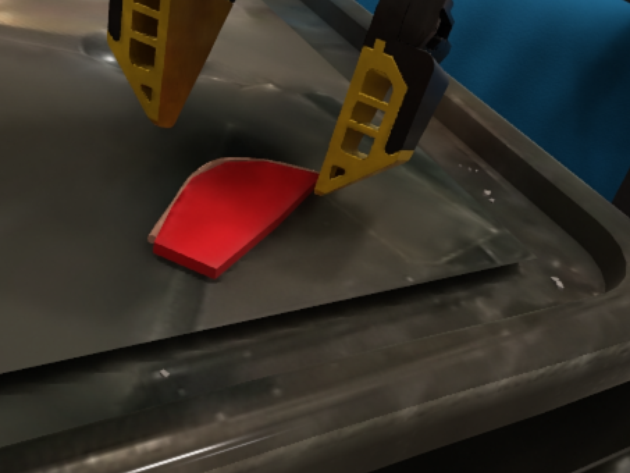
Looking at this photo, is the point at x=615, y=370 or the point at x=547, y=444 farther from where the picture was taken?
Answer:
The point at x=547, y=444, it's more distant.
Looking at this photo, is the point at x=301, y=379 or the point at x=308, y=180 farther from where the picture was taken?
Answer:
The point at x=308, y=180, it's more distant.
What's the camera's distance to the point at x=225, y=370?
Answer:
Somewhere near 25.3 centimeters.
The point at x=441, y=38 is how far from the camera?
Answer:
Depth: 26.3 centimeters.
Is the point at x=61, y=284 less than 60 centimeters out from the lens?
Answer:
yes
